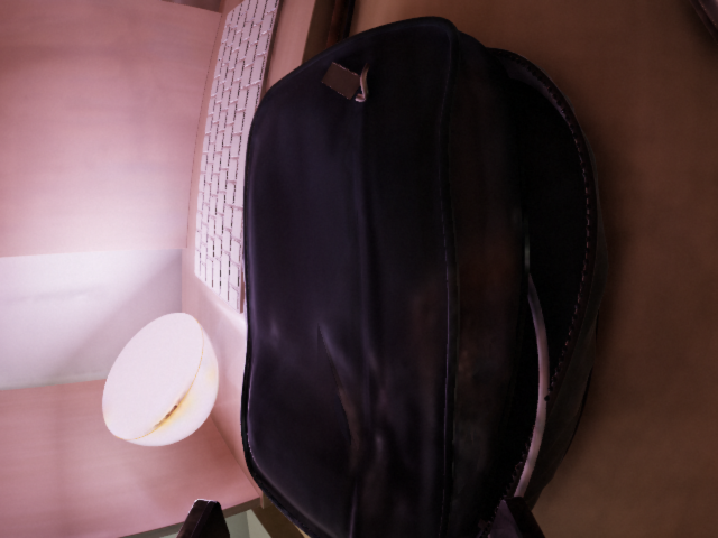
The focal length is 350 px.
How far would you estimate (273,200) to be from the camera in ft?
0.526

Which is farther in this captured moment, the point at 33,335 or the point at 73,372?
the point at 73,372

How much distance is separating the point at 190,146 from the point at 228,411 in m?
0.301

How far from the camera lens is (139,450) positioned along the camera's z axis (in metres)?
0.295

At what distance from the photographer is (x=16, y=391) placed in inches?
11.12

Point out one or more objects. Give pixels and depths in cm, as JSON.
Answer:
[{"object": "white lamp", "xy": [165, 378], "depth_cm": 27.2}]

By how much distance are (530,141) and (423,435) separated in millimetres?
107

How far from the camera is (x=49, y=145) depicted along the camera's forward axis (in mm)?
247

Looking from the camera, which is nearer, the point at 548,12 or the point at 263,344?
the point at 548,12

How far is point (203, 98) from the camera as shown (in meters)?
0.346

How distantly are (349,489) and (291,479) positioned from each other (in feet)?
0.137

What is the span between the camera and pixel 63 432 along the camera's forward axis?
0.881 feet

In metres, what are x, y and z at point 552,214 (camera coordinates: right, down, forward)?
(0.065, -0.018, 0.103)

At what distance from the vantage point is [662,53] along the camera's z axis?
0.220 feet

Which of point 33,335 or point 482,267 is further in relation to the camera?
point 33,335

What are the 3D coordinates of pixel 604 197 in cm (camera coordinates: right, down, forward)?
(8.0, -2.3, 9.3)

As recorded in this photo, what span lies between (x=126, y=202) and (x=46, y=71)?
18.3cm

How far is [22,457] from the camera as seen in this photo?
0.681 ft
